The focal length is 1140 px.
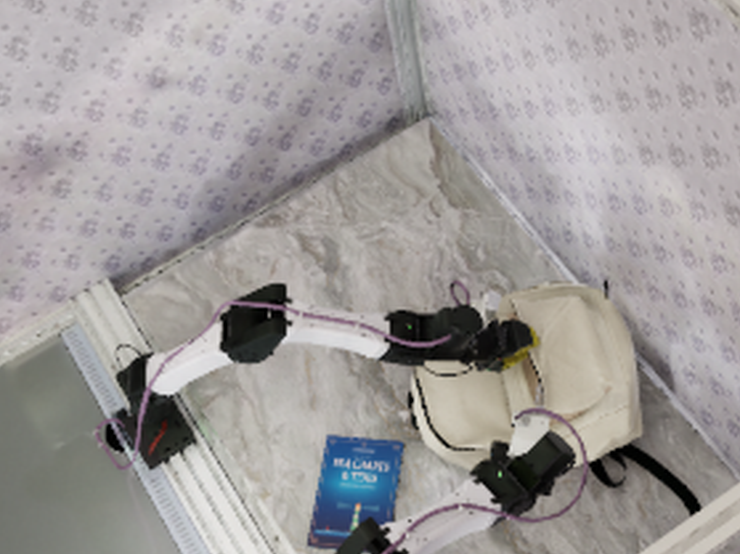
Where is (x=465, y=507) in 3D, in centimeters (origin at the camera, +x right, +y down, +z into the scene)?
(13.2, 31.8, 154.8)

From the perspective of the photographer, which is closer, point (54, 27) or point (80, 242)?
point (54, 27)

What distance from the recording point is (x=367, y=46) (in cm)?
217.3

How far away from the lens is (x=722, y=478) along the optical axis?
1.887 metres

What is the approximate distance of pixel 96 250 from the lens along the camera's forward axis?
7.187ft

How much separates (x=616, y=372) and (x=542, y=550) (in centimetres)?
32.7

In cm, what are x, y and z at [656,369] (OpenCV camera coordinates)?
(51.6, 16.7, 201.0)

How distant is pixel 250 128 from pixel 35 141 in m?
0.415

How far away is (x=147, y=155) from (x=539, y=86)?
72.6 centimetres

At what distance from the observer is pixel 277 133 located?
7.283ft

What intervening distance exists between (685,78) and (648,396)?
773 mm

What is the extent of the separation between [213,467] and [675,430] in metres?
0.821

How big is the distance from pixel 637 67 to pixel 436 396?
76.3cm

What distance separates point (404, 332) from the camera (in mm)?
1858

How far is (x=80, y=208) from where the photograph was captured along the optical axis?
2.082 metres

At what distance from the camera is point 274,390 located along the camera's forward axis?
209.4 centimetres

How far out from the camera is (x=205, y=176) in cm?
219.9

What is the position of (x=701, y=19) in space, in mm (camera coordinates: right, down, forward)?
(373, -290, 1262)

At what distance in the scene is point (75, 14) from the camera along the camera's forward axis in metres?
1.765

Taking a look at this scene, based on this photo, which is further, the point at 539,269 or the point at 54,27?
the point at 539,269
